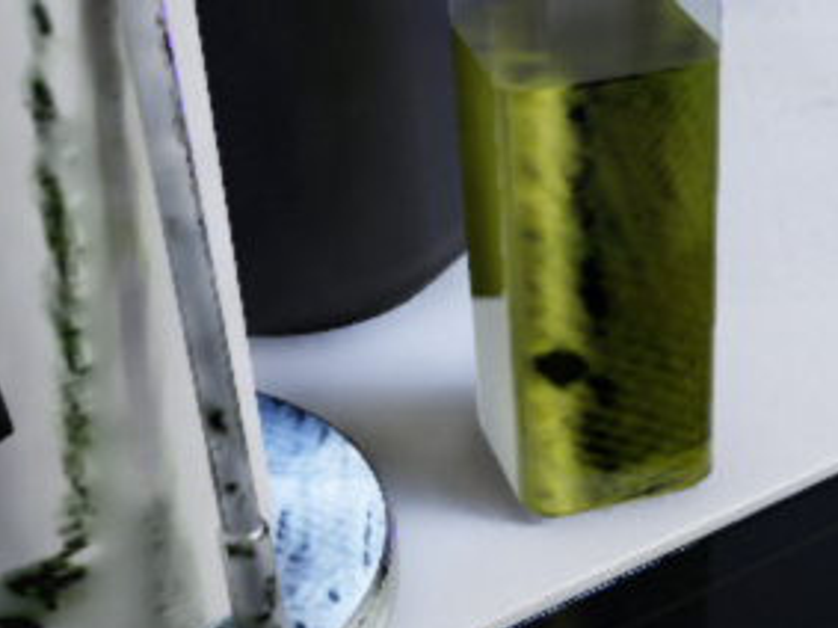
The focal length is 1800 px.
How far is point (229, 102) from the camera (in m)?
0.531
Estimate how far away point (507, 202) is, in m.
0.440
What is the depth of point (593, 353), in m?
0.466
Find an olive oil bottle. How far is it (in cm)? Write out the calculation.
Pixel: (638, 318)
Edge pixels: (468, 259), (716, 259)
Span in the image = 716 - 468 = 248 px
True span ~ 6.9 cm
Depth = focal length * true span / span in the image = 1800 * 6.9 / 248 = 50.1 cm
